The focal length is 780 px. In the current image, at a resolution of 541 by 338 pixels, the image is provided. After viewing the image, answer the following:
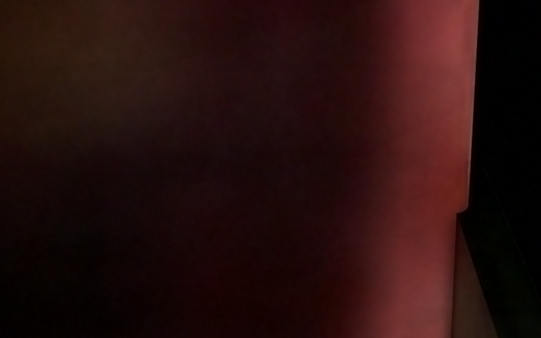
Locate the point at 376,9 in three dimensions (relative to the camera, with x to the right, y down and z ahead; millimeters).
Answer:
(12, -18, 87)

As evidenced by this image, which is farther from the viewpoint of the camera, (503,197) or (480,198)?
(503,197)

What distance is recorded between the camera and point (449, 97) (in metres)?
0.09

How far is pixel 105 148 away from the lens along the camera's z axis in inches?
3.54

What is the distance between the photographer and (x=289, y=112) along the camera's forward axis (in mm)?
89

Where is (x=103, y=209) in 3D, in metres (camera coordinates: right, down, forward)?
(-0.020, 0.005, 0.091)

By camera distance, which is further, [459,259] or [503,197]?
[503,197]

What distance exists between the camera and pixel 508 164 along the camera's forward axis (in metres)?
0.15

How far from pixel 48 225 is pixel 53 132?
0.036 ft

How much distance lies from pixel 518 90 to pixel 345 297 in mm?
66

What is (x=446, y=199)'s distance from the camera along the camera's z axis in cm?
9.1

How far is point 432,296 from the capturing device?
93 millimetres

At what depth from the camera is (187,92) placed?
8.9cm

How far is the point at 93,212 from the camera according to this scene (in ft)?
0.30

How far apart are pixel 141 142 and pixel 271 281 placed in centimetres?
2.2

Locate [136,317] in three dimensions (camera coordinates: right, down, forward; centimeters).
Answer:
(-1.6, 1.8, 9.4)

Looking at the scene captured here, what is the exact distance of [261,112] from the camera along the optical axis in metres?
0.09

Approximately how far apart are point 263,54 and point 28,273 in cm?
3.8

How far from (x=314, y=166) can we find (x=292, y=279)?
1.4cm
